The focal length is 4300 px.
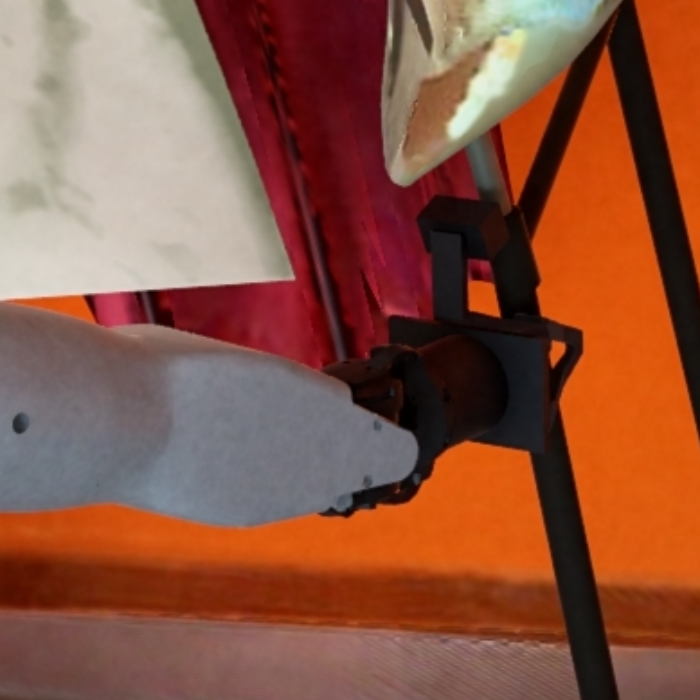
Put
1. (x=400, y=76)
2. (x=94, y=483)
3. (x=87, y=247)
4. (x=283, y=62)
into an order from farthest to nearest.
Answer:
(x=283, y=62), (x=87, y=247), (x=400, y=76), (x=94, y=483)

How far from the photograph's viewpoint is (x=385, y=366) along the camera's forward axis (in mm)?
2280

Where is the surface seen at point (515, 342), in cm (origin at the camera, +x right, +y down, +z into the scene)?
(9.0, -0.4, 234.9)

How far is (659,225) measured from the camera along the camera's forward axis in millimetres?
2666

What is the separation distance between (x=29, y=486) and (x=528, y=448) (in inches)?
14.81

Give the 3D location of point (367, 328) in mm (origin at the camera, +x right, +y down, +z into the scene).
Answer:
(11, -14, 2730)

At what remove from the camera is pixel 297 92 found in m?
2.648

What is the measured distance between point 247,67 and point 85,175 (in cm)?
28.4

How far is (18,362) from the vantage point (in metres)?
2.060

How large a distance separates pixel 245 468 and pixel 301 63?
1.707 ft

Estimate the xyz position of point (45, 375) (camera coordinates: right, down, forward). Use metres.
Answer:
(-0.147, 0.012, 2.070)

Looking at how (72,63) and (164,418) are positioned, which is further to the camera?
(72,63)

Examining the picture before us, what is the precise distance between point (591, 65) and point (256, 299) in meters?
0.345

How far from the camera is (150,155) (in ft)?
7.938

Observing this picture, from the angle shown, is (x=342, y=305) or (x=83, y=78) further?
(x=342, y=305)

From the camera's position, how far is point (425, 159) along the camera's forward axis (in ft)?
7.400

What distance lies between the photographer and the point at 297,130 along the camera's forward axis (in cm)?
266.6

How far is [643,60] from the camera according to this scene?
2611mm

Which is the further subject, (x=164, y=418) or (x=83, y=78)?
(x=83, y=78)

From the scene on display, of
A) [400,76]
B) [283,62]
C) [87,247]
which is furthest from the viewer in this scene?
[283,62]

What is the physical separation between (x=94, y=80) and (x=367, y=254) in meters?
0.358

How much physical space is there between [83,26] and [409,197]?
39.3cm

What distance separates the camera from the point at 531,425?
2356mm
